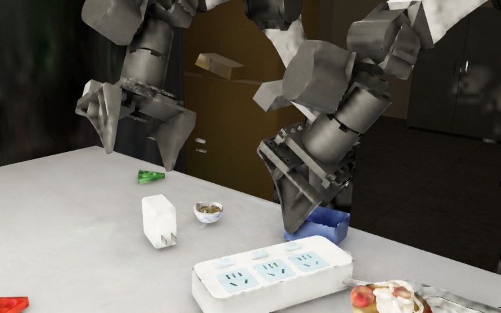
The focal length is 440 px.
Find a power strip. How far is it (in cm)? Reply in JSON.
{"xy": [290, 285], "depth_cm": 43.6}
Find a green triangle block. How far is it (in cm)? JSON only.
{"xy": [148, 175], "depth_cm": 78.7}
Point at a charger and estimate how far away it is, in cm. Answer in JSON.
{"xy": [160, 225], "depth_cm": 53.9}
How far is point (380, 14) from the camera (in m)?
0.50
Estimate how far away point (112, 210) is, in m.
0.66
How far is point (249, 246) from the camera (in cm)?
56.2
